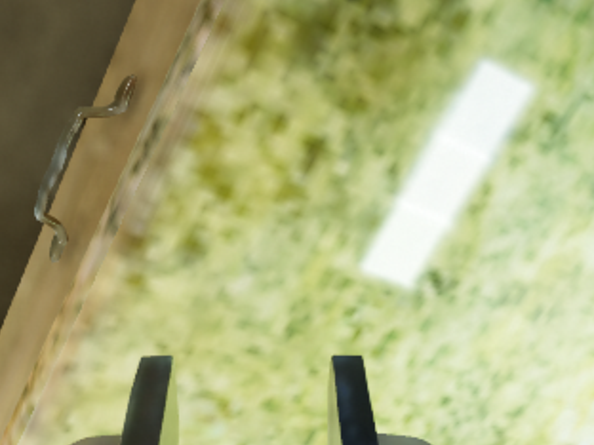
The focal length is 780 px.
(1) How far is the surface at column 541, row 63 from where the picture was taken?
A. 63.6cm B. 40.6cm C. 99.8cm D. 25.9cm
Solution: B
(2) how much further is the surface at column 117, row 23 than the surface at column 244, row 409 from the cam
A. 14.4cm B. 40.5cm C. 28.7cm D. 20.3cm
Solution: C
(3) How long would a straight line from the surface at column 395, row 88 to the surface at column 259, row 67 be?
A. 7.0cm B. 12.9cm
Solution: A
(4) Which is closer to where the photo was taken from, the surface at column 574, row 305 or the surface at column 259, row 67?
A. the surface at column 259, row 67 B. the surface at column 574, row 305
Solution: A
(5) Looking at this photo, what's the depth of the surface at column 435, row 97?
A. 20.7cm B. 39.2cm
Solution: B
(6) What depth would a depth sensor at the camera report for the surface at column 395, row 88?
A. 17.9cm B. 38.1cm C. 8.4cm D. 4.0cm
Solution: B
